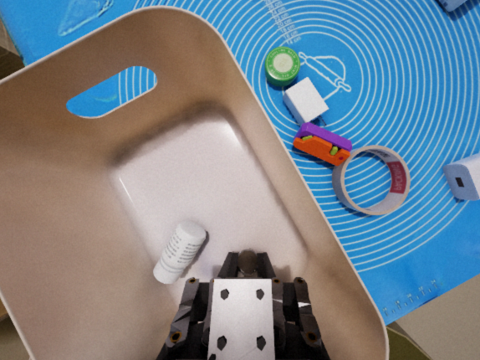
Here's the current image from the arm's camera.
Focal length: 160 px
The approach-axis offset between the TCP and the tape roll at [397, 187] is 0.8 centimeters.
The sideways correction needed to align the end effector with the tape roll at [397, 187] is 19.2 centimeters right.
